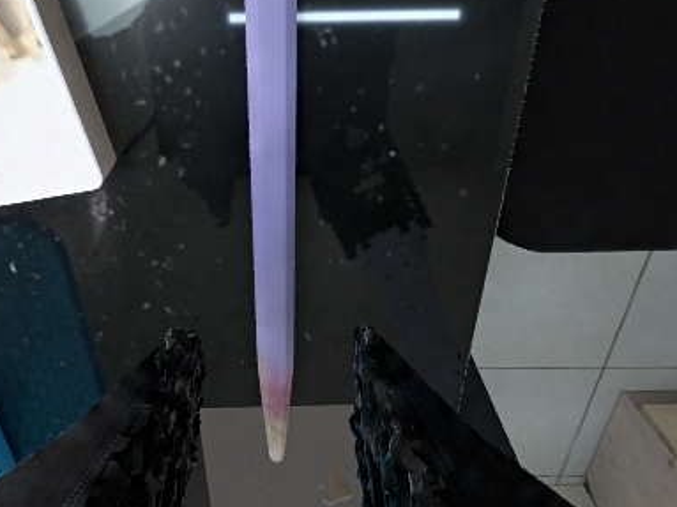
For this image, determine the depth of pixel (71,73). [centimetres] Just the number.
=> 9
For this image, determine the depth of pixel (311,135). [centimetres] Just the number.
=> 11
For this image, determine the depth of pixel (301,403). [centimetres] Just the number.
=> 15
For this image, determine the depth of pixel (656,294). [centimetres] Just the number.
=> 120
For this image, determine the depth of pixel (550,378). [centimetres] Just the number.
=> 133
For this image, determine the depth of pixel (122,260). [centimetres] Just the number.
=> 12
